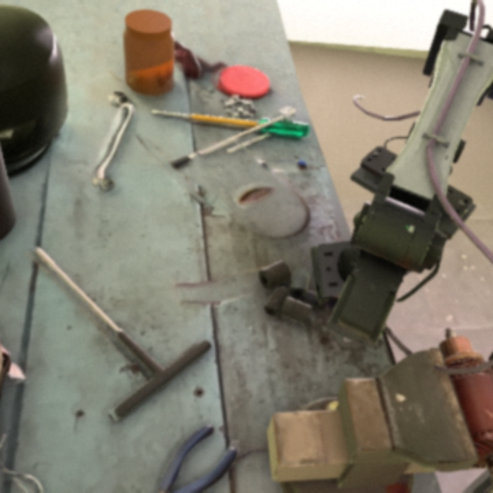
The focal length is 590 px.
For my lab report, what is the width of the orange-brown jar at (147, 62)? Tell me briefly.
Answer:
roughly 9.3 centimetres
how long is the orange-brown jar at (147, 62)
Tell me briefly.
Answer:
I make the orange-brown jar at (147, 62) about 15.3 centimetres.
